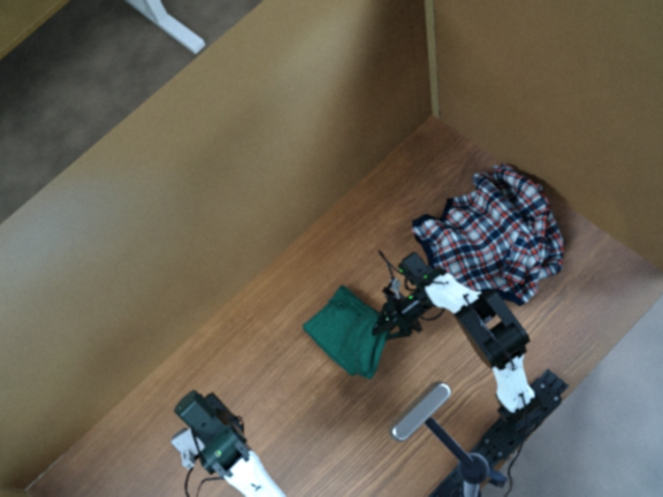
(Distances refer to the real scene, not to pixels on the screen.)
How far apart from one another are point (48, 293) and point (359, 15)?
34.95 inches

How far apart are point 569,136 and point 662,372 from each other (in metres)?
1.14

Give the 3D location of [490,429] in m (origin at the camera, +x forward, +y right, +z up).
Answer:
(1.600, 0.371, -0.423)

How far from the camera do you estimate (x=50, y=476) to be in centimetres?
176.6

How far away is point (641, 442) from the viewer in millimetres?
2249

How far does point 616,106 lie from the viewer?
1.39 metres

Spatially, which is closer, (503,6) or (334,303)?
(503,6)

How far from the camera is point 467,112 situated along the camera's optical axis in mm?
1862

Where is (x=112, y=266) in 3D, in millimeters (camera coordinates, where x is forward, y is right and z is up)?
(1427, -473, -38)

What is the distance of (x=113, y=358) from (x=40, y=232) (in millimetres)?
535

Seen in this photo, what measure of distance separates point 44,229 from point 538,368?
3.855ft

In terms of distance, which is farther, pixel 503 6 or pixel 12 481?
pixel 12 481

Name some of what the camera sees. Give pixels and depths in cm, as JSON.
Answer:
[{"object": "green cloth", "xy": [362, 352], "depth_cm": 164.6}]

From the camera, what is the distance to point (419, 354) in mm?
1736

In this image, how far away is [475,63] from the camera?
165.7 cm

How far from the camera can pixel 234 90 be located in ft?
4.42

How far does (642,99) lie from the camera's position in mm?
1323

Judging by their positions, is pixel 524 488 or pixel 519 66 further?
pixel 524 488
